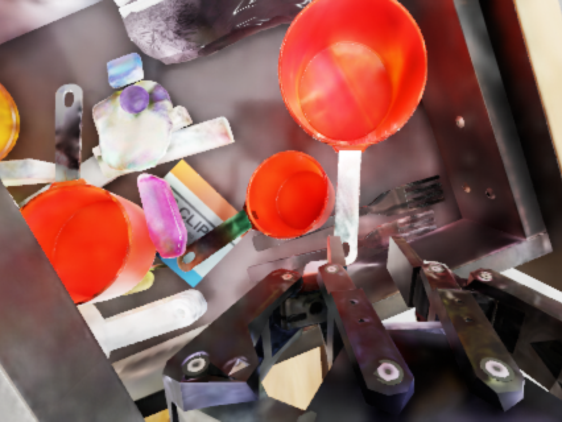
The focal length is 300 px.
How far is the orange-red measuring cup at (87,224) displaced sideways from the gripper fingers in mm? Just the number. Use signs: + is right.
-188
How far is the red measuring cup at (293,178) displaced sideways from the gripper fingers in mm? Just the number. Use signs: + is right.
-43
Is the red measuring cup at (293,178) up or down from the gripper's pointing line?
up
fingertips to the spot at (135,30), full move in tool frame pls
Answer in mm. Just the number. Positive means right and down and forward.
(-145, -128, 72)
